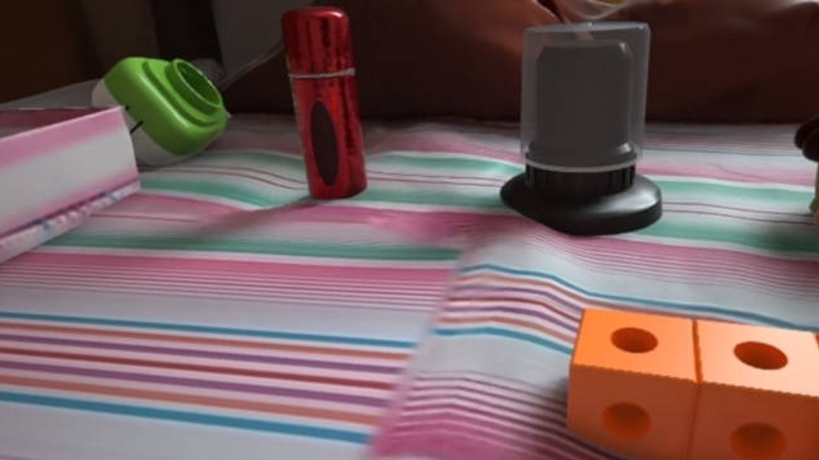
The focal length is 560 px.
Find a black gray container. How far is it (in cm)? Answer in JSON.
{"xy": [591, 193], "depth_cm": 19.2}
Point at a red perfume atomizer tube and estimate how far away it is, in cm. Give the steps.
Position in the image: (325, 84)
Edge pixels: (312, 7), (339, 198)
Size in the image = √((339 - 312)² + (198 - 7)²) = 193 px
True size ≈ 6.8 cm
Depth = focal length · true size / size in the image = 560 · 6.8 / 193 = 19.7 cm
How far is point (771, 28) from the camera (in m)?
0.288
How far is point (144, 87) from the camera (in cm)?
27.4
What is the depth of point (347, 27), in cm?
20.4
